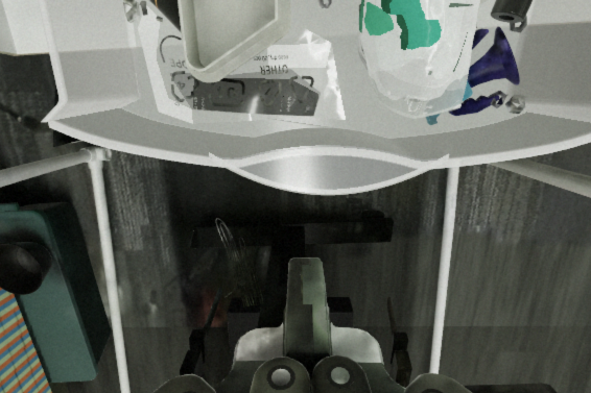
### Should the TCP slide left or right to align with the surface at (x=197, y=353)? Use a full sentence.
The lateral correction needed for the surface at (x=197, y=353) is to the left.

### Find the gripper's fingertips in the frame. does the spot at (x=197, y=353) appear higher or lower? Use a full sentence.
The spot at (x=197, y=353) is lower in the frame.

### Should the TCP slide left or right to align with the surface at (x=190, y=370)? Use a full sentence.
The lateral correction needed for the surface at (x=190, y=370) is to the left.

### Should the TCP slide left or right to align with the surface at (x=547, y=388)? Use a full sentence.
The lateral correction needed for the surface at (x=547, y=388) is to the right.

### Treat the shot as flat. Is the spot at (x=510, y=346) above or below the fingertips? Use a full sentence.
In the shot, the spot at (x=510, y=346) is below the fingertips.

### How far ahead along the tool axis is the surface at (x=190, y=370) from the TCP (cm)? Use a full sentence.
In the pointing direction, the distance still to close between the jaws and the surface at (x=190, y=370) is 14.1 cm.

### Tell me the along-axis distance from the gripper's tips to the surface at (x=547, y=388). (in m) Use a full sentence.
Only counting the approach direction, the surface at (x=547, y=388) is forward of the fingertip plane by 0.123 m.

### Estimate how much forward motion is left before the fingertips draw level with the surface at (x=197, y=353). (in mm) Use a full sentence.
The gripper's remaining advance to be level with the surface at (x=197, y=353) is 165 mm.

